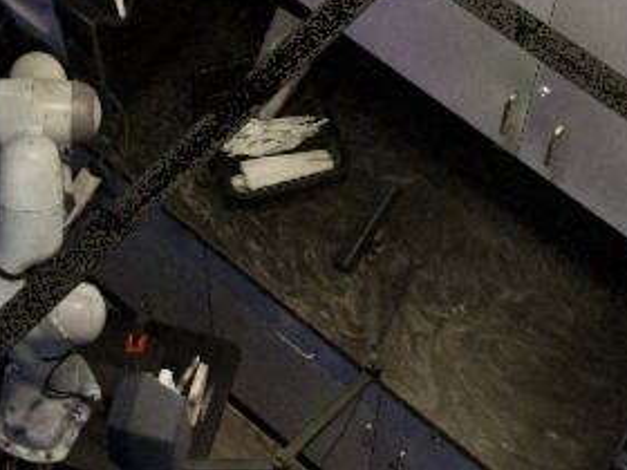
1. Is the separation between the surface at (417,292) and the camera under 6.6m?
Yes.
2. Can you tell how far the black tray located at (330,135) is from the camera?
3.13m.
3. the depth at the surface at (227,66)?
3.19m.
